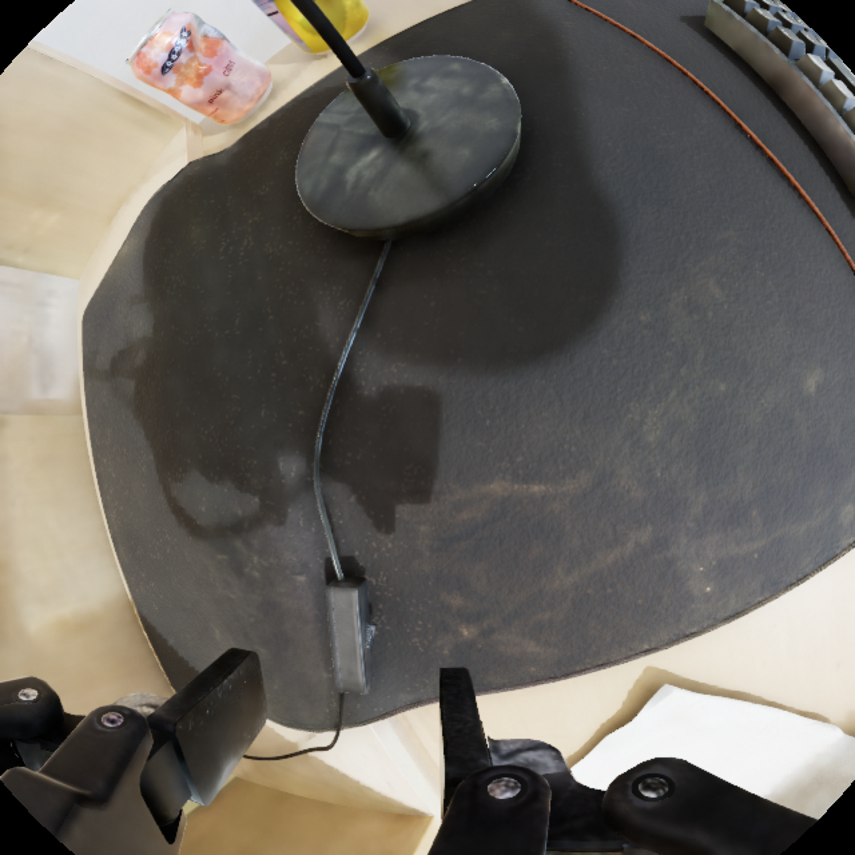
The lateral shift required before the jaws line up with the black desk lamp at (x=416, y=154) is 0.014 metres right.
For the fingertips to be even with the pink soda can at (x=206, y=87), the arm must advance 0.048 metres.
To line up with the spot at pixel (x=86, y=601), the gripper must shift left.
Relative to the jaws, the side-to-side position of the pink soda can at (x=206, y=87) is 0.144 metres left.
To bring the jaws onto the pink soda can at (x=206, y=87) vertically in the wrist view, the gripper should travel 0.324 metres up.
From the hand's current position, the spot at pixel (x=804, y=493) is to the right.
I can touch the spot at pixel (x=536, y=464) with my fingertips by moving 0.063 metres right, 0.059 metres up and 0.065 metres forward.
